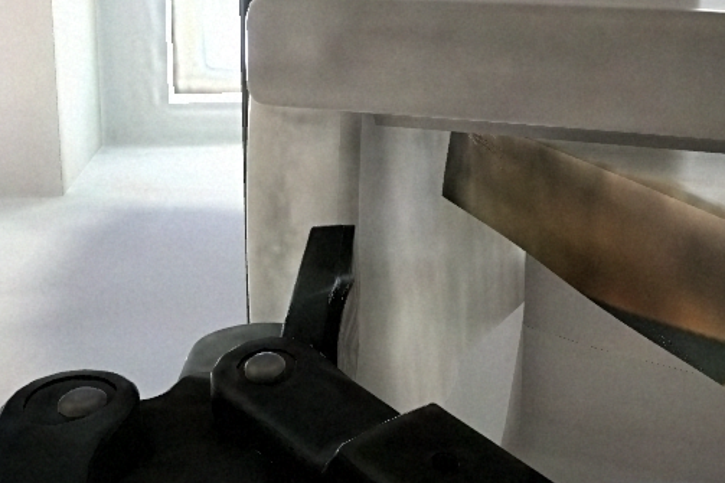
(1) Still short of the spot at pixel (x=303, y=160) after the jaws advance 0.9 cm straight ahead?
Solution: Yes.
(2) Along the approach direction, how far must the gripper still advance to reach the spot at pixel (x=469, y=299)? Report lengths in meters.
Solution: 0.077 m.
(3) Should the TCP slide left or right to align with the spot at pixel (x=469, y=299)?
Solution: Left.
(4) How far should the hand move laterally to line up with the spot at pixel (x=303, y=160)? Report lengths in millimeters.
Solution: 54 mm to the left.
